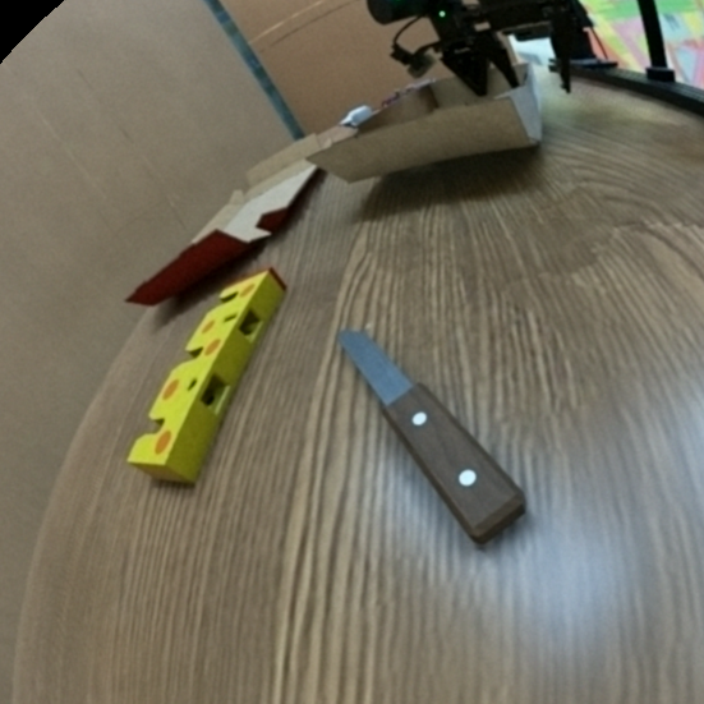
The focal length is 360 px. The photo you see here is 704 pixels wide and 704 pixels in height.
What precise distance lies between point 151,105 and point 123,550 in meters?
0.778

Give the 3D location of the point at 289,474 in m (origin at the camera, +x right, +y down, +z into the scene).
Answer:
(-0.025, 0.046, 0.130)

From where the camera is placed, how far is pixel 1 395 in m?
0.265

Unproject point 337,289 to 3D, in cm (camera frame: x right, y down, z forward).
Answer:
(-0.9, -3.7, 20.8)

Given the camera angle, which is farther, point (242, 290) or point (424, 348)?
point (242, 290)

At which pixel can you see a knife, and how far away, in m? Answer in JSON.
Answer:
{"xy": [474, 493], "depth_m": 0.077}

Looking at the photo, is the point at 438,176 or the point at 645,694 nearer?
the point at 645,694

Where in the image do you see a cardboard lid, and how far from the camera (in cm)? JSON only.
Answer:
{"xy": [225, 237], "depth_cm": 30.6}

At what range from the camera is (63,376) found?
34.5 centimetres

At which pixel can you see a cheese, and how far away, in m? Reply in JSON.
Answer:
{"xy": [221, 337], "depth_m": 0.196}

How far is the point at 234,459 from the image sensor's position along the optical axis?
0.153m

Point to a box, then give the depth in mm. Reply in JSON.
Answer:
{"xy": [428, 137], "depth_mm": 213}

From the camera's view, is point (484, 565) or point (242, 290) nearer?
point (484, 565)

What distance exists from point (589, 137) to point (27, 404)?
2.031ft

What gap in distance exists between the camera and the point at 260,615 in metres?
0.094

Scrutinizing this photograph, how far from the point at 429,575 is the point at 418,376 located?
72 millimetres

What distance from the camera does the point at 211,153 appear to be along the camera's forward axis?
0.696 metres

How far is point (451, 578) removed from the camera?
7.7cm

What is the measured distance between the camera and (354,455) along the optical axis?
122 millimetres

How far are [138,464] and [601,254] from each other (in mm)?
248

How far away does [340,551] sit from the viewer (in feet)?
0.323
